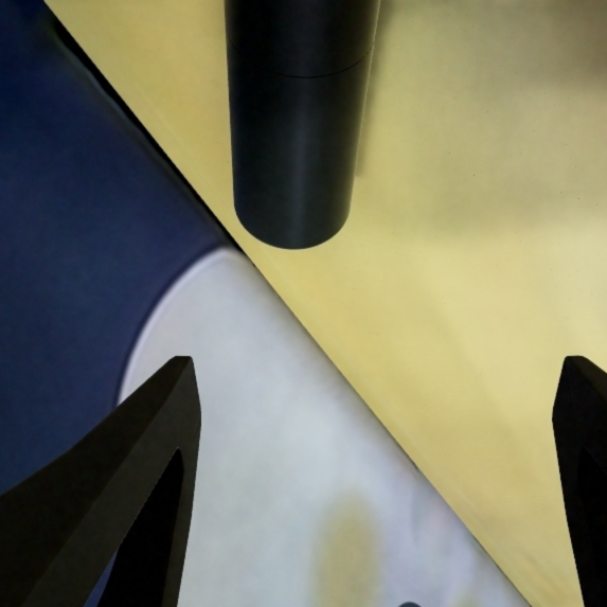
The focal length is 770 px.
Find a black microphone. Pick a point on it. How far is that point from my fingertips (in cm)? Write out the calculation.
Where the fingertips would meet: at (377, 385), depth ≈ 12.5 cm
Black microphone: at (290, 64), depth ≈ 16.5 cm
Forward = object depth - fingertip depth = 16.5 - 12.5 = 4.0 cm
Right of the fingertips ≈ -1.7 cm
Down from the fingertips ≈ -6.5 cm
Distance = √(forward² + right² + down²) = √(4.0² + (-1.7)² + (-6.5)²) = 7.8 cm
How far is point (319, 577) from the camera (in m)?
0.330
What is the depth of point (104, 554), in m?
0.082
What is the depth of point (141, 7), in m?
0.210
